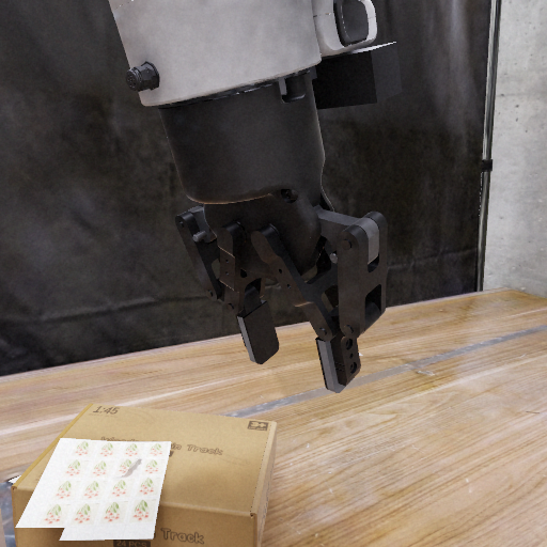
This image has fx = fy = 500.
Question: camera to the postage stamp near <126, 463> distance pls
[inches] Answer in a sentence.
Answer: The distance between the lens and the postage stamp near <126, 463> is 17.2in.

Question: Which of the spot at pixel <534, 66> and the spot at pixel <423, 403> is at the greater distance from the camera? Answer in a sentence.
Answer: Given the spot at pixel <534, 66> and the spot at pixel <423, 403>, the farther one from the lens is the spot at pixel <534, 66>.

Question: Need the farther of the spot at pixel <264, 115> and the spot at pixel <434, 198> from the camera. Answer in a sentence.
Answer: Between the spot at pixel <264, 115> and the spot at pixel <434, 198>, the more distant from the lens is the spot at pixel <434, 198>.

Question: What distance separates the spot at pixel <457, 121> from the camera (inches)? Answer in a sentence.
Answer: The camera sees the spot at pixel <457, 121> at a depth of 48.2in.

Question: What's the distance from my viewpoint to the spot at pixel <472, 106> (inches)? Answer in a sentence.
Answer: From where the picture was taken, the spot at pixel <472, 106> is about 49.5in away.

